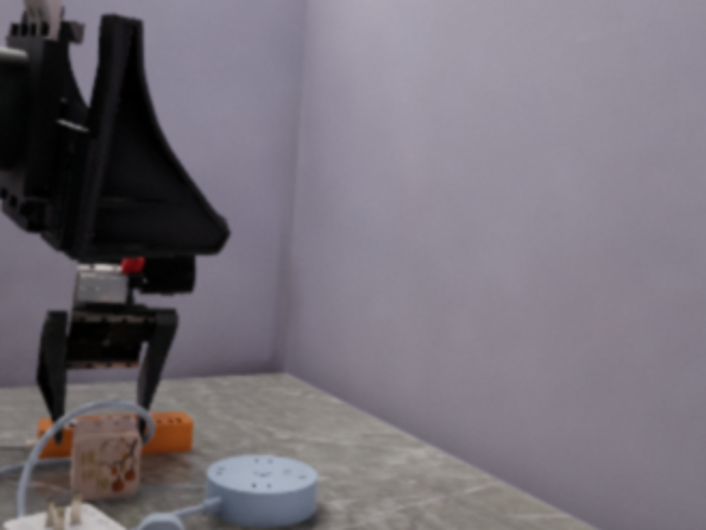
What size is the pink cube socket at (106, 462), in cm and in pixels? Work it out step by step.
Physical span ≈ 7.0 cm
Opposite edges: (106, 418), (106, 497)
Span in pixels = 497 − 418 = 79 px
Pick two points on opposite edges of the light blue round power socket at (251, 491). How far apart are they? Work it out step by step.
Physical span ≈ 9.7 cm
Opposite edges: (206, 491), (317, 491)
Span in pixels = 317 − 206 = 111 px
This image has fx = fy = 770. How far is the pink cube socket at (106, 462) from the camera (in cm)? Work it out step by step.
Distance from the camera = focal length × physical span / span in pixels = 770 × 7.0 / 79 = 68.2 cm
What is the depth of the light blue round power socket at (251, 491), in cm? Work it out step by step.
Distance from the camera = focal length × physical span / span in pixels = 770 × 9.7 / 111 = 67.3 cm
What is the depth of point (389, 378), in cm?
101.4
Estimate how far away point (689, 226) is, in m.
0.639
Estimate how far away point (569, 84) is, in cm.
77.1
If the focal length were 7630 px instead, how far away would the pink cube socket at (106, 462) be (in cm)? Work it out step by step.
Distance from the camera = focal length × physical span / span in pixels = 7630 × 7.0 / 79 = 676.1 cm
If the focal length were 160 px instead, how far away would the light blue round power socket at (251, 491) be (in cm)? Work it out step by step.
Distance from the camera = focal length × physical span / span in pixels = 160 × 9.7 / 111 = 14.0 cm
